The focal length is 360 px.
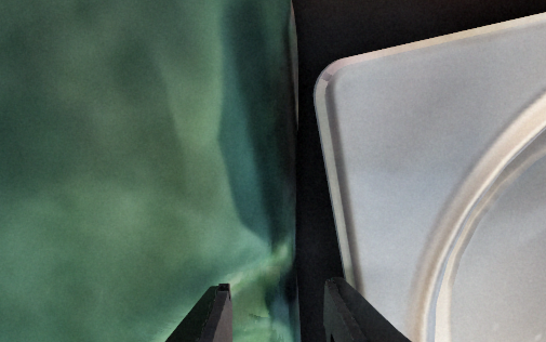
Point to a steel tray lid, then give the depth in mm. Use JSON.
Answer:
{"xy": [407, 214], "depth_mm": 102}

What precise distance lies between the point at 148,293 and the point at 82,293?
2.0cm

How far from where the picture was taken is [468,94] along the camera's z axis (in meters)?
0.095

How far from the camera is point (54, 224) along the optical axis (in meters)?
0.105

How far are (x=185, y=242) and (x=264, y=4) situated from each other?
0.238 ft

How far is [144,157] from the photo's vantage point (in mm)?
104

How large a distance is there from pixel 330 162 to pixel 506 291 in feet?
0.278

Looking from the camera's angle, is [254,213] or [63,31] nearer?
[63,31]

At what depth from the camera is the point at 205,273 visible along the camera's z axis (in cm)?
11.5

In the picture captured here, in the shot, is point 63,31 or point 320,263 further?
point 320,263

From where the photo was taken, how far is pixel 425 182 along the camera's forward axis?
100 millimetres

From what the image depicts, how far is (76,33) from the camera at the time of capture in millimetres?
93

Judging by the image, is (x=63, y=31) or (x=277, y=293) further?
(x=277, y=293)

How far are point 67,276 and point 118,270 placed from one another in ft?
0.049

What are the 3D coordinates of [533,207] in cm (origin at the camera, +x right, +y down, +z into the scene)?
(8.4, 1.2, 11.6)

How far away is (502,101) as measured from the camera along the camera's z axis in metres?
0.097

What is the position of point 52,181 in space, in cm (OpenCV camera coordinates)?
(-6.2, 0.3, 10.2)

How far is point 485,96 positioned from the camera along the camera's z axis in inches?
3.79
